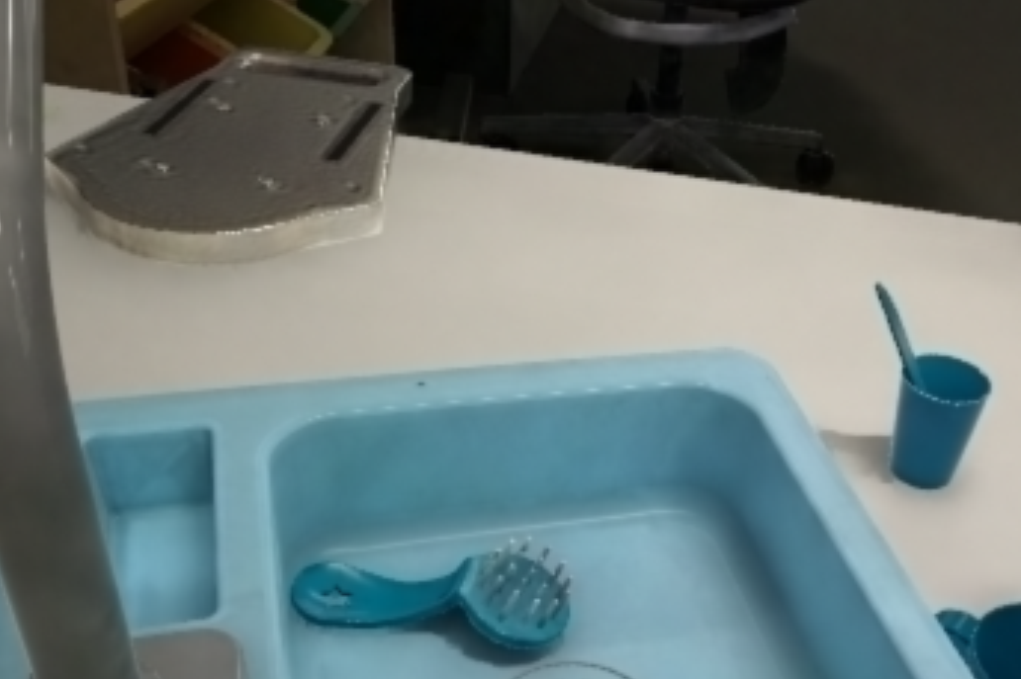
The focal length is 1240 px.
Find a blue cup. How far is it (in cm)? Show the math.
Pixel: (942, 431)
Edges: (905, 483), (955, 359)
Apparent size = √((955 − 905)² + (483 − 359)²) = 134 px
Physical size ≈ 6.3 cm
Depth = focal length × physical size ÷ apparent size = 1240 × 6.3 ÷ 134 = 58.3 cm
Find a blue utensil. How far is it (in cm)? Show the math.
Pixel: (538, 618)
Edges: (290, 593), (569, 593)
Apparent size = 569 − 290 = 279 px
Physical size ≈ 9.4 cm
Depth = focal length × physical size ÷ apparent size = 1240 × 9.4 ÷ 279 = 41.8 cm
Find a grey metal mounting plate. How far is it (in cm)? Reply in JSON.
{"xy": [313, 164], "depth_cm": 73.8}
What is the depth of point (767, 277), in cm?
73.4
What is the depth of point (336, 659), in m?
0.408
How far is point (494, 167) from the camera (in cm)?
81.0
